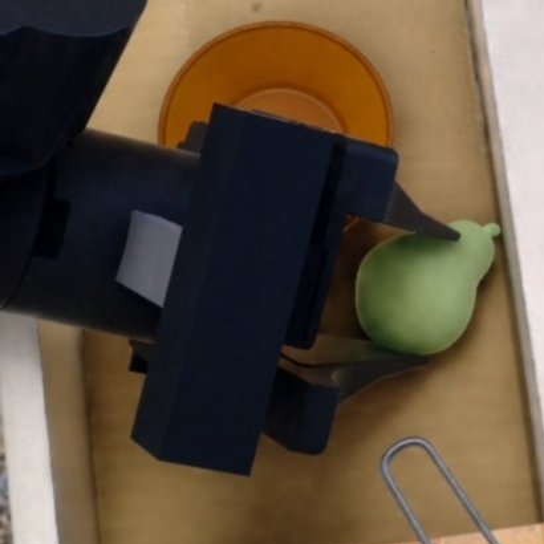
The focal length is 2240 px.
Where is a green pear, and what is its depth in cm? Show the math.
Location: (409, 293)
Endpoints: (359, 265), (476, 294)
Size in the image = sqrt((476 - 359)**2 + (294 - 265)**2) = 121 px
True size ~ 3.9 cm
Distance from the camera = focal length * true size / size in the image = 2240 * 3.9 / 121 = 72.2 cm
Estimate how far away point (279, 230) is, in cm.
56.3
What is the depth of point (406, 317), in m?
0.721
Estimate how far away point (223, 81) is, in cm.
76.6
